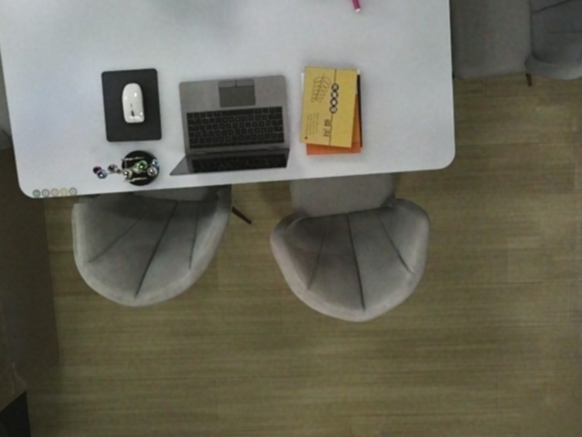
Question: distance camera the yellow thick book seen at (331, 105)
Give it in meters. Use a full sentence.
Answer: In this image, the depth of the yellow thick book seen at (331, 105) is roughly 1.54 m.

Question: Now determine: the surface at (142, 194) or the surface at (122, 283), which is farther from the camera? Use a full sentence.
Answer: In this photo, of the surface at (142, 194) and the surface at (122, 283), the more distant one is the surface at (142, 194).

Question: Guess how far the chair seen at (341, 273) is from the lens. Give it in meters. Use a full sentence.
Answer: The depth of the chair seen at (341, 273) is 1.65 m.

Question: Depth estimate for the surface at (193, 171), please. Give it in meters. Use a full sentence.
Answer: From the viewpoint of this photo, the surface at (193, 171) is 1.46 m away.

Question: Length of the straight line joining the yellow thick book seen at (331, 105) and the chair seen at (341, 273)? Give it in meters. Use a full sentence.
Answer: The segment joining the yellow thick book seen at (331, 105) and the chair seen at (341, 273) has a length of 0.48 m.

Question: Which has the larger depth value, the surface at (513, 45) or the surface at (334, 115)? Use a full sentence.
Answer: Of the surface at (513, 45) and the surface at (334, 115), the one with the larger depth is the surface at (513, 45).

